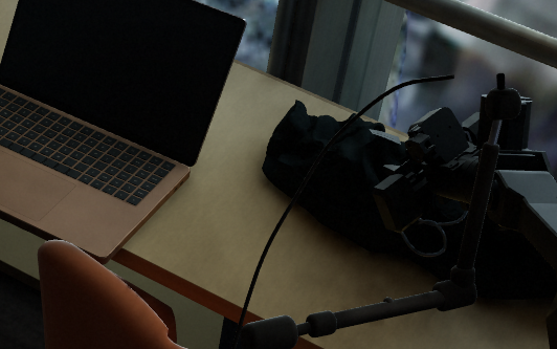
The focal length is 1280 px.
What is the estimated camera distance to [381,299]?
1.592 metres

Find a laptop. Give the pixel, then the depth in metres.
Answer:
(98, 36), 1.742 metres

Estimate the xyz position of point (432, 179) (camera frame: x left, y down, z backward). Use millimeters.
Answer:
(-183, 6, -1523)

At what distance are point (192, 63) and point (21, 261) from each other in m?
1.012

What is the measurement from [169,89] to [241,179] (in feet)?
0.510

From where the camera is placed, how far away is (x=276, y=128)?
1.789 m

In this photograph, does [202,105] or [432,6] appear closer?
[202,105]

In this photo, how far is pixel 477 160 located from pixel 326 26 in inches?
21.88

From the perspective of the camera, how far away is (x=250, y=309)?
1.543 m

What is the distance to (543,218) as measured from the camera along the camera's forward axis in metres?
1.299

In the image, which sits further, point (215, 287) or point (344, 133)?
point (344, 133)

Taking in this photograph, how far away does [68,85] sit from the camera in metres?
1.766

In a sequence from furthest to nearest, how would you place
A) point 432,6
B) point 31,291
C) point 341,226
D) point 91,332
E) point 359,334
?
point 31,291 > point 432,6 > point 341,226 > point 359,334 > point 91,332

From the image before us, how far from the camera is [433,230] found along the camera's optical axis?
161.0cm

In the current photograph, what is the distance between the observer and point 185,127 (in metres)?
1.714

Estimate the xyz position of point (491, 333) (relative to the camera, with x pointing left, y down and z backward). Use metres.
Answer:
(-0.261, 0.195, -1.573)

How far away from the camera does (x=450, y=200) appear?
5.277ft

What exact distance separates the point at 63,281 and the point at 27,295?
114.7 centimetres
